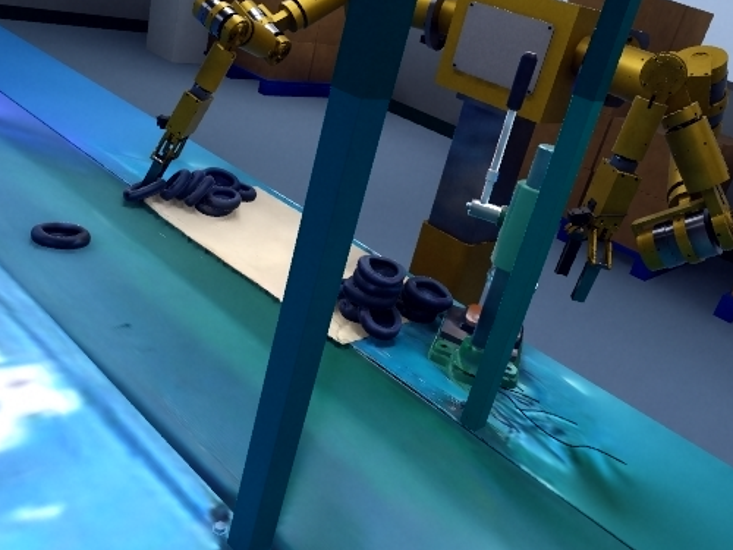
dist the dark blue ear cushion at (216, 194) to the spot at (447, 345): 0.67 m
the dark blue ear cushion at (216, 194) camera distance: 1.61 m
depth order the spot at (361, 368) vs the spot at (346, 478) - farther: the spot at (361, 368)
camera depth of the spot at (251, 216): 1.62 m
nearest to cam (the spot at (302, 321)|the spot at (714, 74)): the spot at (302, 321)
